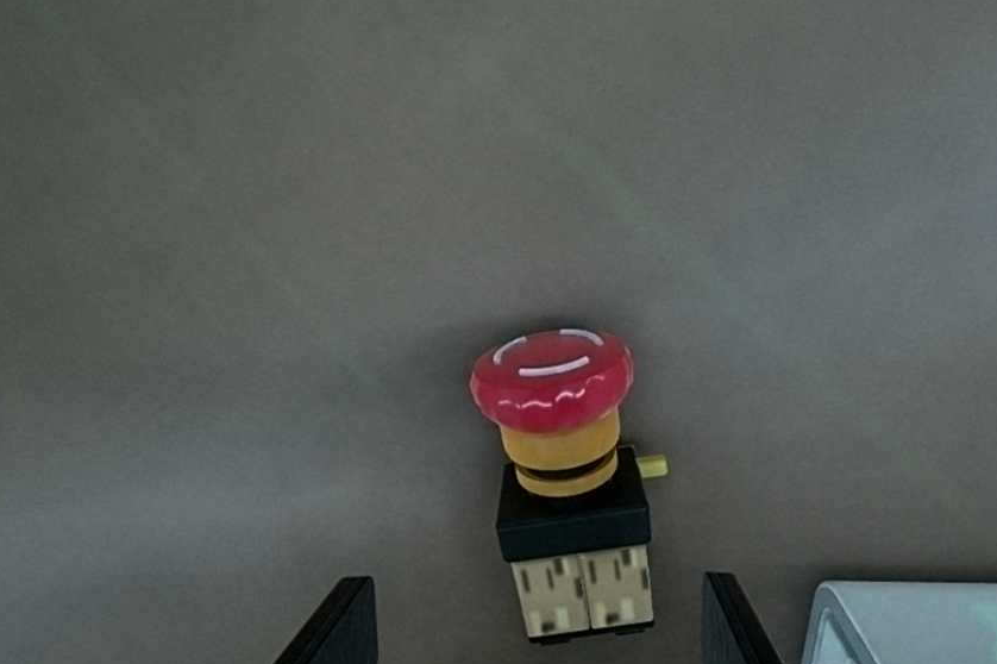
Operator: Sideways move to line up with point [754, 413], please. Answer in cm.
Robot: 5.9 centimetres to the right
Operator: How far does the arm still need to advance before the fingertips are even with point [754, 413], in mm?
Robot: 47 millimetres
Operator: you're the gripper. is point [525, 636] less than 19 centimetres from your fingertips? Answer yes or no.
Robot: yes
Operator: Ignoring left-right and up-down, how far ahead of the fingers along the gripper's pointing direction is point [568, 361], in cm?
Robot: 1.5 centimetres
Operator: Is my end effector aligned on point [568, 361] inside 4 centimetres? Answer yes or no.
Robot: no
